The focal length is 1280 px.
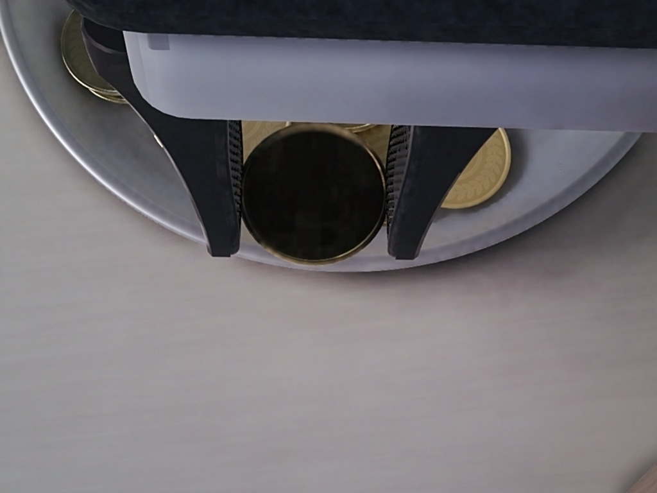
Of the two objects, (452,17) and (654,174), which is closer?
(452,17)

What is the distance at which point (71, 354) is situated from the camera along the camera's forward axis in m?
0.343

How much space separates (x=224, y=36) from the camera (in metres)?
0.139

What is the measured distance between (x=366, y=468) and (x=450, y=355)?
38 millimetres

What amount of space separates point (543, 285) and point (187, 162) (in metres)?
0.136

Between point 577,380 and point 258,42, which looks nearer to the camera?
point 258,42

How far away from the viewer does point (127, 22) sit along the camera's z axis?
13.4cm

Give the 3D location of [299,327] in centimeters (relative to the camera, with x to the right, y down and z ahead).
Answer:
(-0.8, 2.2, 34.6)

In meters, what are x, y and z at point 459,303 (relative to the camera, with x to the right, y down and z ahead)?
(0.036, 0.016, 0.348)

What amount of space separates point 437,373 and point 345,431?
0.029 m

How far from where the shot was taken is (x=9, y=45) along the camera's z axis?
1.150 ft

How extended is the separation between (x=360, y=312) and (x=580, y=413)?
6.4 cm

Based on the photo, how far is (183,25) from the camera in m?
0.134

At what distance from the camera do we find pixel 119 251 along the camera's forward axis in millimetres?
352

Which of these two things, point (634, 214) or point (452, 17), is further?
point (634, 214)

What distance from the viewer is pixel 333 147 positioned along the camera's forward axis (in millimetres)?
289

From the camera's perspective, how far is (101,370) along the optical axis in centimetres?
34.1
